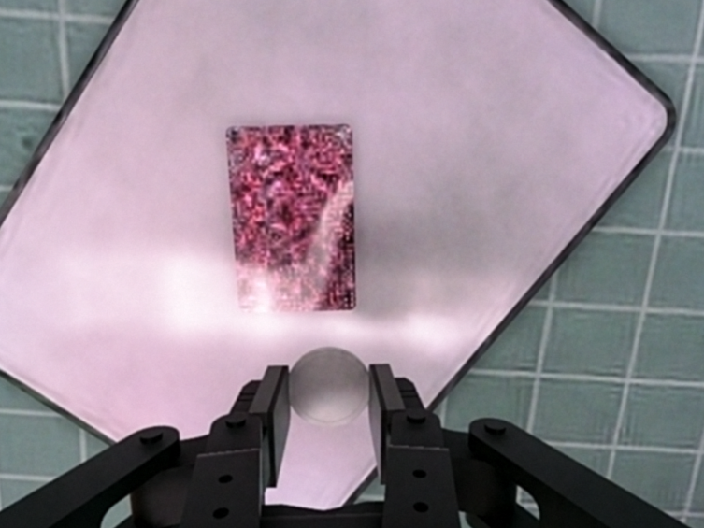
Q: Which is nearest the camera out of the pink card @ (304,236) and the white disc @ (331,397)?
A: the white disc
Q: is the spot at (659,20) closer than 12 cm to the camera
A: no
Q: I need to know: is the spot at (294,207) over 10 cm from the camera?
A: yes
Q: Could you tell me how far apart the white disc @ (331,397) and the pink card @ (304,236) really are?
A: 8.6 cm
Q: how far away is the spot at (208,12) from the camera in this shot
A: 20.1 cm
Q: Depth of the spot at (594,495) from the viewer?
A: 8.2 cm
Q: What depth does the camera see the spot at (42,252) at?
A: 21.7 cm
